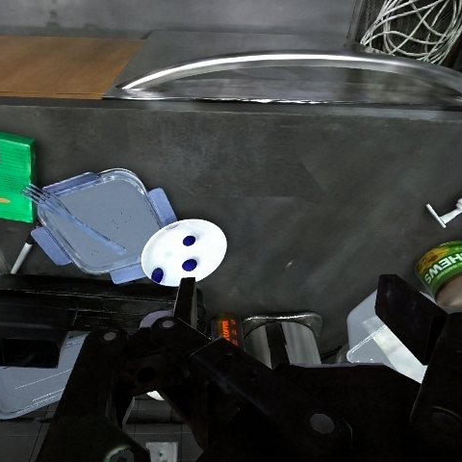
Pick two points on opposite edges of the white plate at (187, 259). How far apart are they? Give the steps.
Actual size: about 13.9 cm
Edges: (141, 261), (227, 243)
Size in the image = sqrt((227 - 141)^2 + (261 - 243)^2) = 88 px
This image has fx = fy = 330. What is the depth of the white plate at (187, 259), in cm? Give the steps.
Depth = focal length * actual size / size in the image = 330 * 13.9 / 88 = 52.1 cm
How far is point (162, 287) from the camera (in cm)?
59.1
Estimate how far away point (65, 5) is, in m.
1.054
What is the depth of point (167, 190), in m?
0.487
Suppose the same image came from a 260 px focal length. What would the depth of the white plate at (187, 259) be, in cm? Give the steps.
Depth = focal length * actual size / size in the image = 260 * 13.9 / 88 = 41.1 cm
